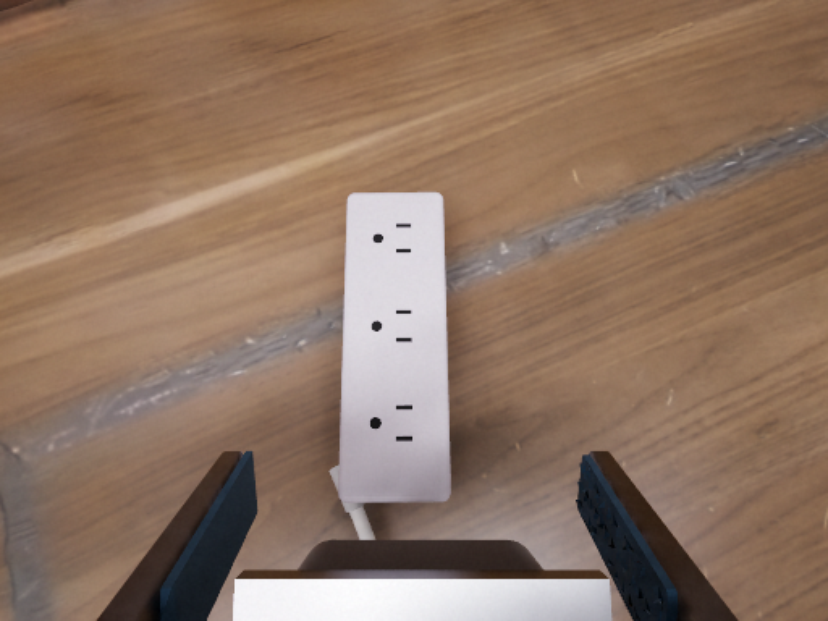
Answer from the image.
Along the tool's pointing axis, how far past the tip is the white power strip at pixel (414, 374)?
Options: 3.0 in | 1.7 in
3.0 in
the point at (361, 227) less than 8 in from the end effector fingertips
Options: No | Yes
Yes
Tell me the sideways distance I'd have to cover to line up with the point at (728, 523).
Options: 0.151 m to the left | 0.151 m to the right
0.151 m to the right
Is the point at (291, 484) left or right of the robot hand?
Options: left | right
left
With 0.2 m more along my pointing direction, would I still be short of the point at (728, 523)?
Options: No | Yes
No
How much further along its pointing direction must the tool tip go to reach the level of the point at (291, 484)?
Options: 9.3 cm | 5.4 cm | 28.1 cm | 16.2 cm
9.3 cm
